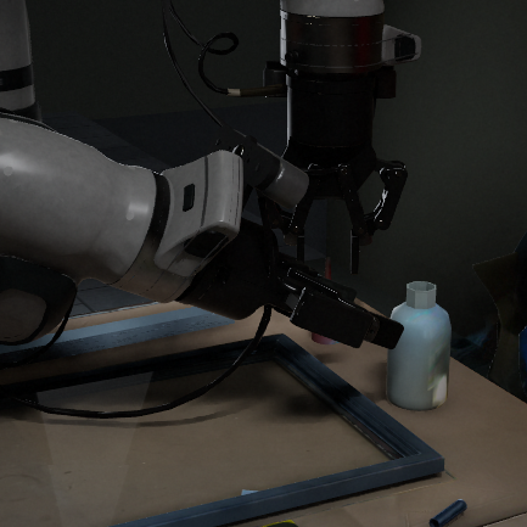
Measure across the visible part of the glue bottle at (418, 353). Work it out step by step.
True size ~ 10.8 cm
Edges: (415, 411), (422, 281)
Size in pixels = sqrt((422 - 415)**2 + (411 - 281)**2) = 130 px
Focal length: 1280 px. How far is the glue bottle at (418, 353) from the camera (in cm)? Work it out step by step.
Depth = focal length * true size / size in pixels = 1280 * 10.8 / 130 = 106.3 cm
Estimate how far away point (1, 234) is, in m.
0.855
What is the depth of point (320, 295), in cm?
93.6
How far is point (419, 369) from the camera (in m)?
1.050
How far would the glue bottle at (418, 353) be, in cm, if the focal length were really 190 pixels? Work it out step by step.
Depth = focal length * true size / size in pixels = 190 * 10.8 / 130 = 15.8 cm
